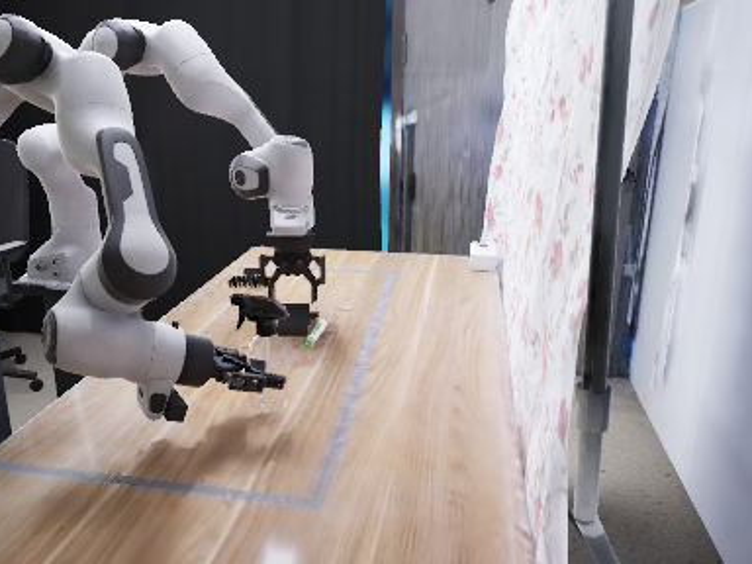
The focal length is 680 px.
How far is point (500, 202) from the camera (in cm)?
195.1
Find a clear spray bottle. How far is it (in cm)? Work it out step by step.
Pixel: (259, 359)
Edges: (267, 336), (267, 413)
Size in the image = 413 − 336 = 77 px
True size ≈ 12.0 cm
Distance from the camera = focal length × true size ÷ size in the image = 680 × 12.0 ÷ 77 = 106.0 cm
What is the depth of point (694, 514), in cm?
221.9
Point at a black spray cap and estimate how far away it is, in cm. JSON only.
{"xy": [251, 306], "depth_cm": 102.1}
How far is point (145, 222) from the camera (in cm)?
88.6
